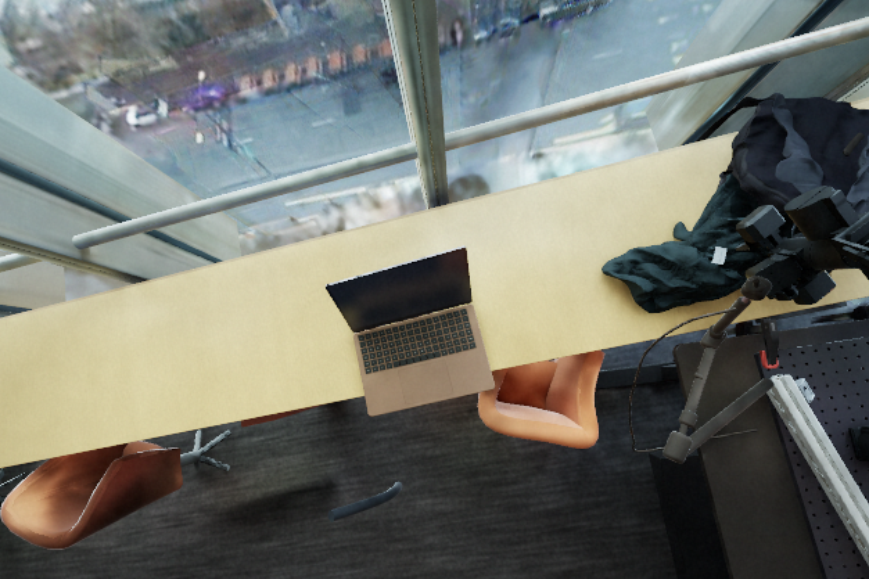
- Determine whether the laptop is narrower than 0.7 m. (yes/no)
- Yes
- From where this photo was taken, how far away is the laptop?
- 1.011 m
